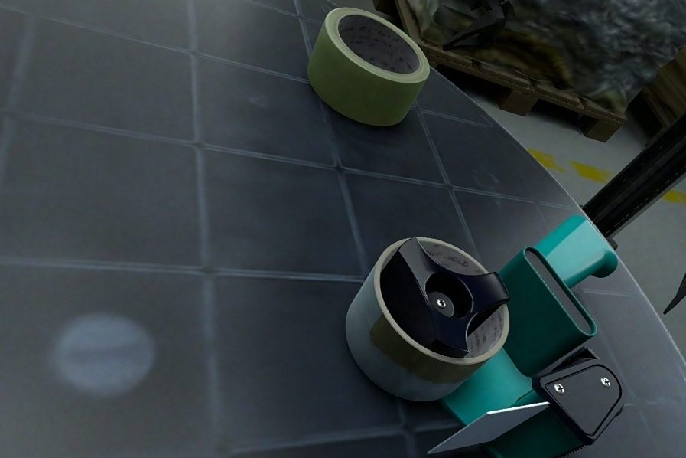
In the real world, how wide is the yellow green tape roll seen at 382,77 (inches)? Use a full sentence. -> The yellow green tape roll seen at 382,77 has a width of 3.7 in.
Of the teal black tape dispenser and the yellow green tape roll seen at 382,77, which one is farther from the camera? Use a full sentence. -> In this photo, of the yellow green tape roll seen at 382,77 and the teal black tape dispenser, the more distant one is the yellow green tape roll.
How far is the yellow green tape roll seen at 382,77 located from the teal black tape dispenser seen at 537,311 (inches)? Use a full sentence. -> The distance separating the yellow green tape roll seen at 382,77 and the teal black tape dispenser seen at 537,311 is roughly 8.7 in.
